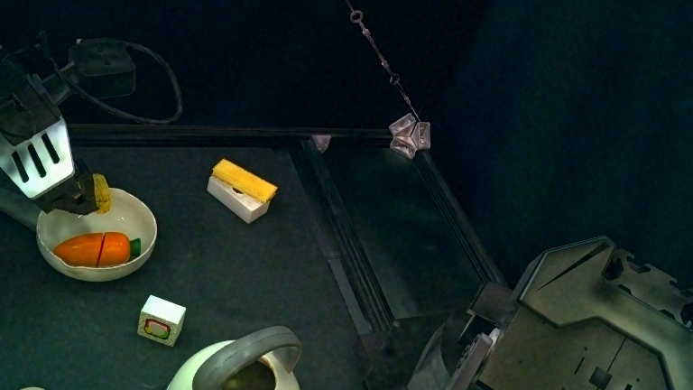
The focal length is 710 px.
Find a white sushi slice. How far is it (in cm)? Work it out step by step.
Pixel: (162, 316)
Opposite edges: (140, 313), (181, 328)
Size in the image = √((181 − 140)² + (328 − 313)²) = 44 px
Real size ≈ 4.3 cm
Distance = focal length × real size ÷ size in the image = 710 × 4.3 ÷ 44 = 69.4 cm
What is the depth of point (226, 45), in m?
0.834
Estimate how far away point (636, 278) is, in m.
0.304
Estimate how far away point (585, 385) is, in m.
0.295
